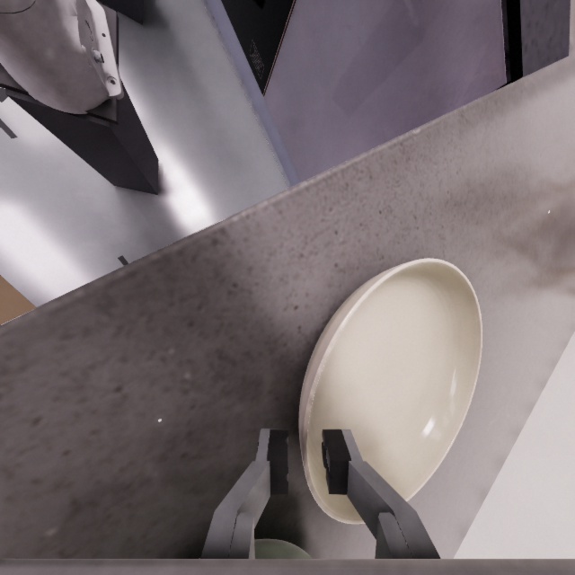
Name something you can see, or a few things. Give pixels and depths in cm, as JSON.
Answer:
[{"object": "black panel", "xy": [267, 28], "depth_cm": 57.7}]

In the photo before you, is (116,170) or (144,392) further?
(116,170)

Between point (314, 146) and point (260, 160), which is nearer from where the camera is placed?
point (314, 146)

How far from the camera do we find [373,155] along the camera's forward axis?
5.01 inches

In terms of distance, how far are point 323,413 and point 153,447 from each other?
104 mm

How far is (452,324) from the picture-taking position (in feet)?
0.585

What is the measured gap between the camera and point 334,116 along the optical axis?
0.566 meters

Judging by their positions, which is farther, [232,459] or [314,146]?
[314,146]

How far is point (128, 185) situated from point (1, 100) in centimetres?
38.1

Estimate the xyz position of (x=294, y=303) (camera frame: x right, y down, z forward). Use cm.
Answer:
(0.4, 1.0, 11.5)

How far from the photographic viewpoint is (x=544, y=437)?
1.143ft

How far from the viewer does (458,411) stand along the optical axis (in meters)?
0.177

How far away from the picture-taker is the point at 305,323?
4.74 inches

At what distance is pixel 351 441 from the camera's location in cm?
8.6

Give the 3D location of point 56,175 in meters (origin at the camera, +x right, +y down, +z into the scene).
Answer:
(-0.812, -0.393, 0.623)

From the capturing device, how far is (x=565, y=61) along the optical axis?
24.5cm

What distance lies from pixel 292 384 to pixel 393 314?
102 millimetres

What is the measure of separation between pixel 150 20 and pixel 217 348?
1291 millimetres
